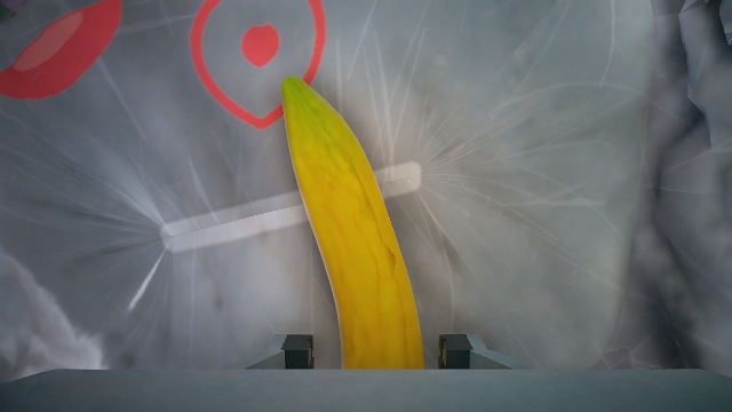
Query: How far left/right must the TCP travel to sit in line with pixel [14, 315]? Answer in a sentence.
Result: Seen from the wrist camera, pixel [14, 315] is offset from the fingertips by 14.3 cm to the left.
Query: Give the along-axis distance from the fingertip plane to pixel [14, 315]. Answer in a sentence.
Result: The remaining forward travel before the fingers are even with pixel [14, 315] is 0.6 cm.
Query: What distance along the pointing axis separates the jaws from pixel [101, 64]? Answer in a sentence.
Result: The approach depth from the fingertips to pixel [101, 64] is about 0.6 cm.
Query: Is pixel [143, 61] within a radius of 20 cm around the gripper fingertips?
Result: yes
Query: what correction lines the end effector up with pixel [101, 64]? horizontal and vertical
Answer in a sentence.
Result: Pointing the fingers straight at pixel [101, 64] calls for a shift of 10.2 cm to the left and 10.9 cm up.
